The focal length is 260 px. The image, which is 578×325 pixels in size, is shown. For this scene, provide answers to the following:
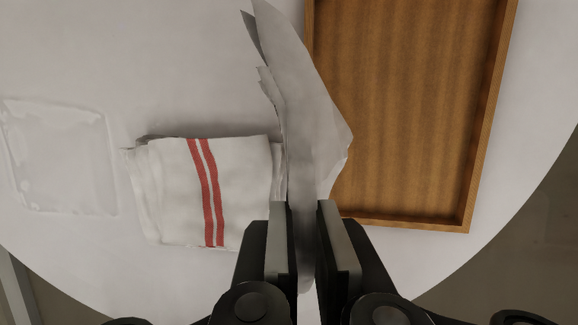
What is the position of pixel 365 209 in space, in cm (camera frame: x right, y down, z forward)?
(9.0, 5.6, 30.1)

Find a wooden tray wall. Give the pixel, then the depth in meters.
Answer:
[483, 116], 0.240 meters

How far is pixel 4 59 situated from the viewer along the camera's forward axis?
339mm

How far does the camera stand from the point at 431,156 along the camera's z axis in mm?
273

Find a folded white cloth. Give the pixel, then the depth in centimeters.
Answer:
(306, 155), 7.9 centimeters

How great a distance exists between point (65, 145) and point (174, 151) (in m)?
0.197

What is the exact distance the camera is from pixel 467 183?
0.864 feet

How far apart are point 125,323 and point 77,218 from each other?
1.529ft

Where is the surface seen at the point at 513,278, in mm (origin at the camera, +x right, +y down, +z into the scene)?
(935, 481, 1058)

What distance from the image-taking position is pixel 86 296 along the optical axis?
1.414ft

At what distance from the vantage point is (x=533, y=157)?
26.4 centimetres

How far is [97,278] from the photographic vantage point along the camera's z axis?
415mm

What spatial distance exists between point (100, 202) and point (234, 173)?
0.758ft

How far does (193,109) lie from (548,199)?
1.288 m

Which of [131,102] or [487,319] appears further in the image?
[487,319]

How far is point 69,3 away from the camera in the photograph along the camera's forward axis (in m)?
0.304

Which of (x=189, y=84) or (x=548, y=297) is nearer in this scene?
(x=189, y=84)

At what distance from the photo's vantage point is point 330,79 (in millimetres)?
270

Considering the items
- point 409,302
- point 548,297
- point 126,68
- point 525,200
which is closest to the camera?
point 409,302
